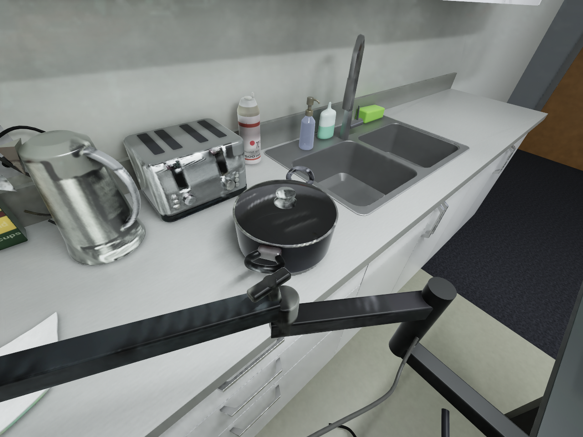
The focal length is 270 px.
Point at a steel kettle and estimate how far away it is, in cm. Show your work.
Position in the image: (69, 196)
Endpoints: (48, 210), (119, 162)
Apparent size = sqrt((119 - 48)^2 + (210 - 162)^2) = 86 px
Actual size ≈ 16.6 cm
Depth = focal length * actual size / apparent size = 270 * 16.6 / 86 = 52.1 cm
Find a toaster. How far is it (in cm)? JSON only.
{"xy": [177, 180], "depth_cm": 66.5}
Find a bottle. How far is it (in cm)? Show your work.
Position in the image: (250, 125)
Endpoints: (247, 96), (251, 164)
Apparent size = sqrt((251 - 247)^2 + (164 - 96)^2) = 68 px
Actual size ≈ 23.0 cm
Depth = focal length * actual size / apparent size = 270 * 23.0 / 68 = 91.3 cm
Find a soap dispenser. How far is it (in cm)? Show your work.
Position in the image: (306, 140)
Endpoints: (304, 150), (313, 96)
Apparent size = sqrt((313 - 304)^2 + (150 - 96)^2) = 55 px
Actual size ≈ 20.0 cm
Depth = focal length * actual size / apparent size = 270 * 20.0 / 55 = 98.2 cm
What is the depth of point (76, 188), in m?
0.506
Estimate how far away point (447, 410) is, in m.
0.308
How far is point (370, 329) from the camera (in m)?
1.495
